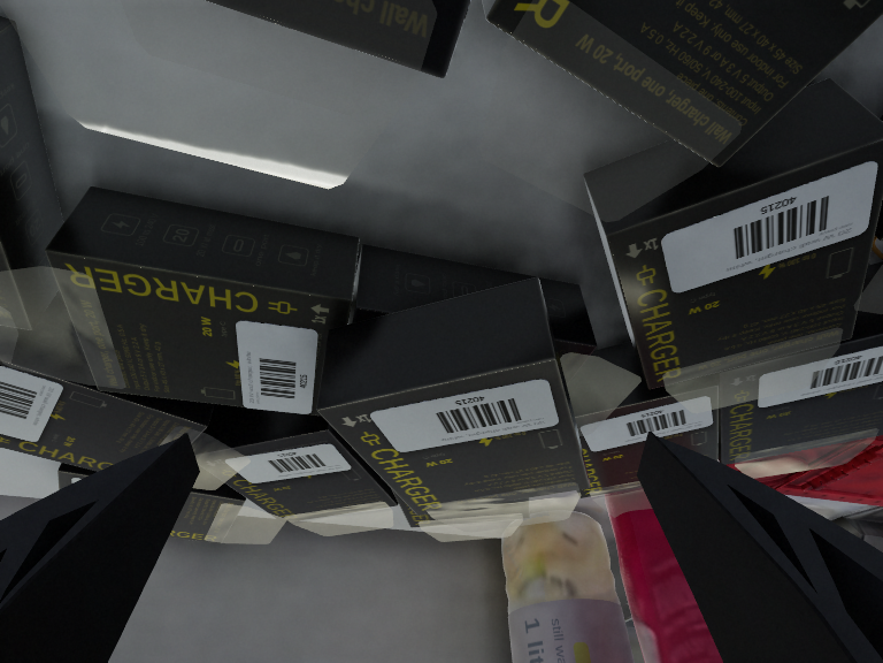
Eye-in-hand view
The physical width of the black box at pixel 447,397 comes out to 7.4 cm.
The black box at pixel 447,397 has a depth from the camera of 15.5 cm.
